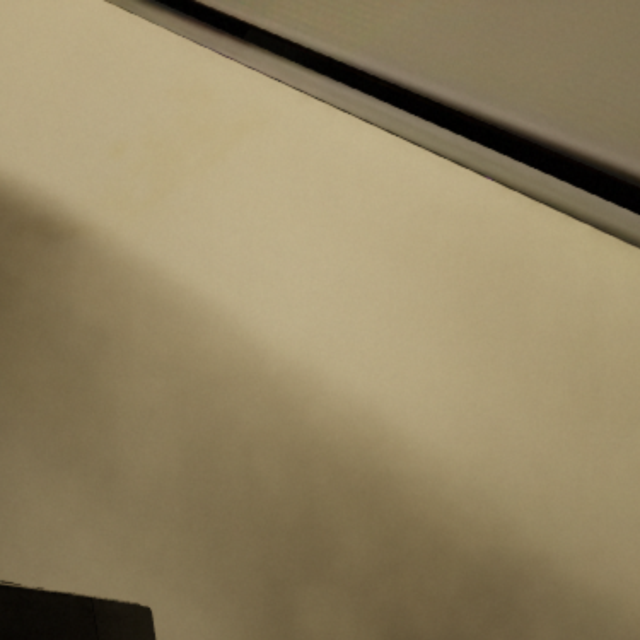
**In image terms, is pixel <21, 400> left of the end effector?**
Yes.

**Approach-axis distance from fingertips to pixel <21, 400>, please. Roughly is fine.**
5 inches.

